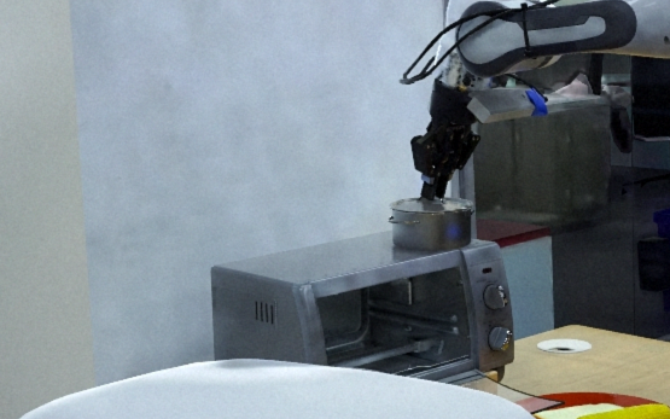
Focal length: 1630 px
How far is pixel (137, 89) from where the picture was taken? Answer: 2.29 m.
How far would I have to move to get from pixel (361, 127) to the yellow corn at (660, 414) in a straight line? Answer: 0.70 m.
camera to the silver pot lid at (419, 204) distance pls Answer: 2.36 m.
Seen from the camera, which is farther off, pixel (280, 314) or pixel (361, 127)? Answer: Pixel (361, 127).
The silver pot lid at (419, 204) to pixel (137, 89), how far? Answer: 0.44 m.
